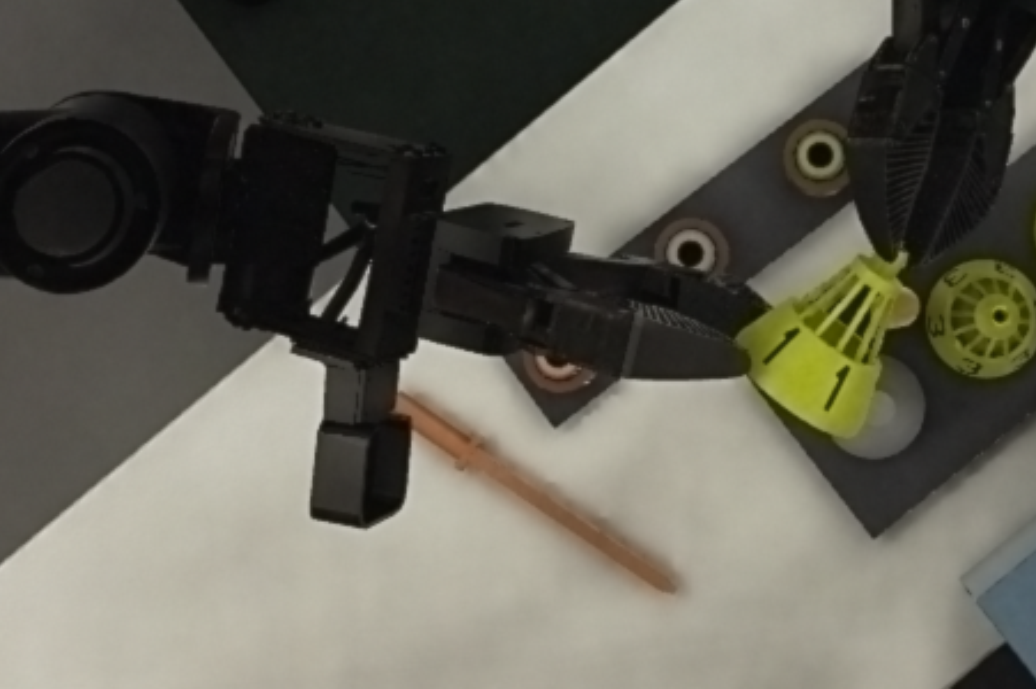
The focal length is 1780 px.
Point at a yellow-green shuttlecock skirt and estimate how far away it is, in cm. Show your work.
Location: (795, 352)
Endpoints: (764, 314), (881, 344)
Size in the image = sqrt((881 - 764)^2 + (344 - 314)^2) = 121 px
Physical size: about 5.1 cm
Distance from the camera = focal length * physical size / size in the image = 1780 * 5.1 / 121 = 75.0 cm
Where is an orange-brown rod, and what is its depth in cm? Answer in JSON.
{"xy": [444, 442], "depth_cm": 100.9}
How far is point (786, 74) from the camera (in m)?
1.047
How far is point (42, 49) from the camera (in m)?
1.864
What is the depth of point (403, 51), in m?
1.534
